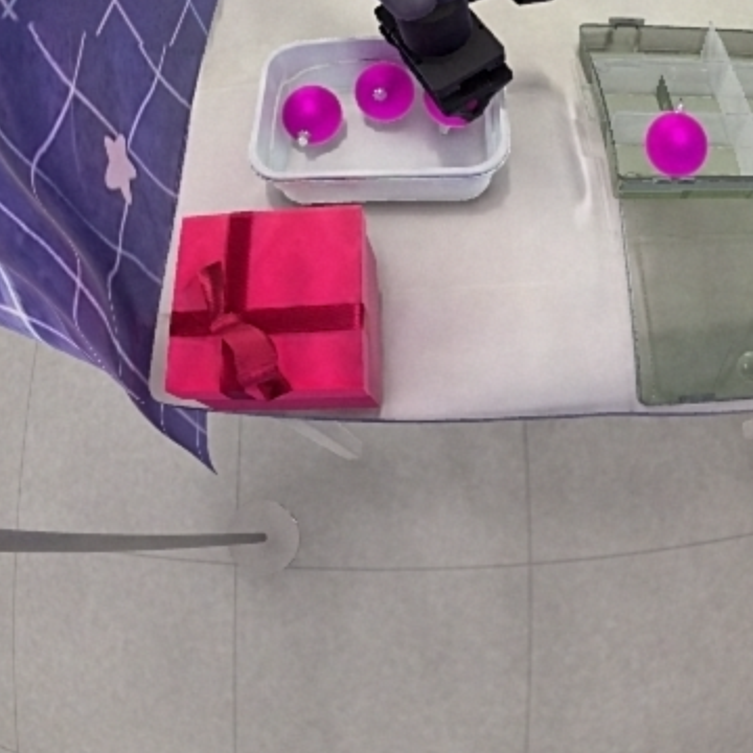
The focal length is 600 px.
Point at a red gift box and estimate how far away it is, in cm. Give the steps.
Location: (293, 314)
Edge pixels: (171, 308), (368, 300)
Apparent span = √((368 − 171)² + (308 − 300)²) = 197 px
Real span ≈ 14.8 cm
Depth = focal length × real span / apparent span = 600 × 14.8 / 197 = 45.1 cm
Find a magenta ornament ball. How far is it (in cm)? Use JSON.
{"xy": [680, 143], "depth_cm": 42.6}
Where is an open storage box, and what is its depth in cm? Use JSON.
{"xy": [743, 239], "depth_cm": 43.6}
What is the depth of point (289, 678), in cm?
104.7
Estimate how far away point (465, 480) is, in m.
1.13
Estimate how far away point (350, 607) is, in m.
1.08
